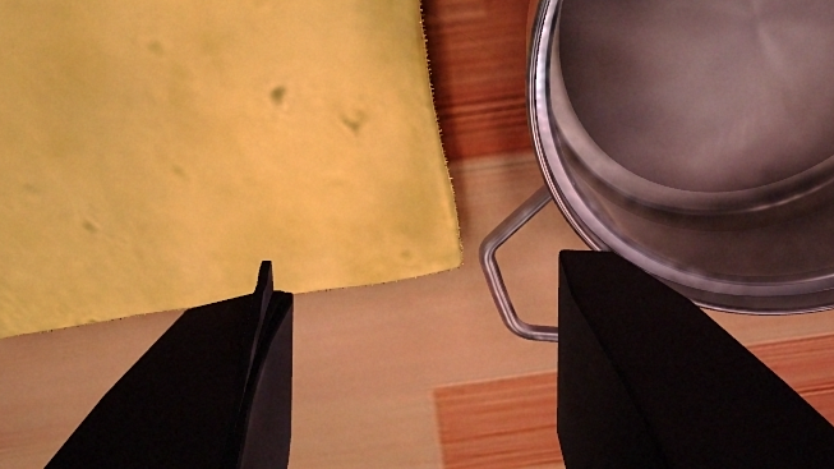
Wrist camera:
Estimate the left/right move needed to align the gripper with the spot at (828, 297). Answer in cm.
7.9cm right
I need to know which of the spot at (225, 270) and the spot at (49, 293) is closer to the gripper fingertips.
the spot at (225, 270)
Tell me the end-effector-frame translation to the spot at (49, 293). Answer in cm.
7.2cm left / 3.7cm down / 5.9cm forward
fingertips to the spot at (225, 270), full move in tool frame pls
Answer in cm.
3.6cm left / 3.3cm down / 6.1cm forward
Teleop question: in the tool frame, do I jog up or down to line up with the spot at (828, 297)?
down
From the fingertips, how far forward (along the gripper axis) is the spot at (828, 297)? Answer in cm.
4.6cm
